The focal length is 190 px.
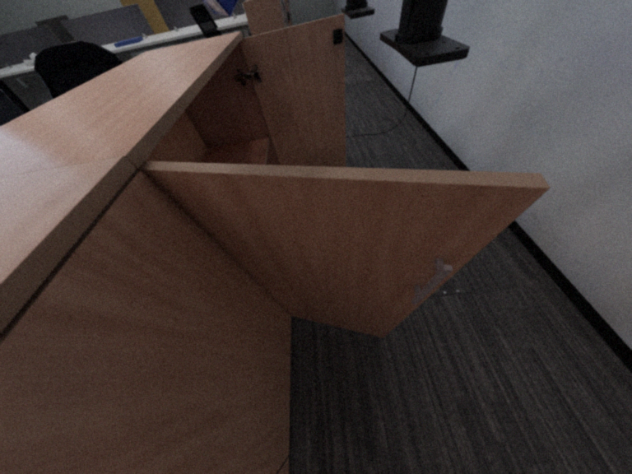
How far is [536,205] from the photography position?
92.2 cm

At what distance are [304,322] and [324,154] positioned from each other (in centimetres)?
101.3

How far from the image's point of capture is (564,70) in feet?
2.48

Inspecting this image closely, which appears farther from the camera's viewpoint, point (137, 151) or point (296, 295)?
point (296, 295)

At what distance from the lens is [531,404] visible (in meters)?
0.67

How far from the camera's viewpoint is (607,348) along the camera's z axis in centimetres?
72.7

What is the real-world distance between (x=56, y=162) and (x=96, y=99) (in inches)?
11.67

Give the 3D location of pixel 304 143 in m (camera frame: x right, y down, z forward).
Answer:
(-0.072, -0.566, 1.144)

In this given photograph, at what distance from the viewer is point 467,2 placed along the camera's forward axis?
1.15m

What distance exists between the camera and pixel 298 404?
0.75m

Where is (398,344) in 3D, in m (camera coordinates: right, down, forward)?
(0.361, 0.468, 0.824)

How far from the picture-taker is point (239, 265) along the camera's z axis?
1.546 feet

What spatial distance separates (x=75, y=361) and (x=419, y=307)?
103.9cm

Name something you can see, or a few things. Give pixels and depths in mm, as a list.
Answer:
- cabinet door [280, 229]: 285 mm

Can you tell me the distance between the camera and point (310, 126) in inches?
42.39

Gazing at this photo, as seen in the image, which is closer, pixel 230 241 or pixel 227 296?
pixel 230 241

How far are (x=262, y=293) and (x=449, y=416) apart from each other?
0.80 m

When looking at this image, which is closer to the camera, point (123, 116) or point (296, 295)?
point (123, 116)
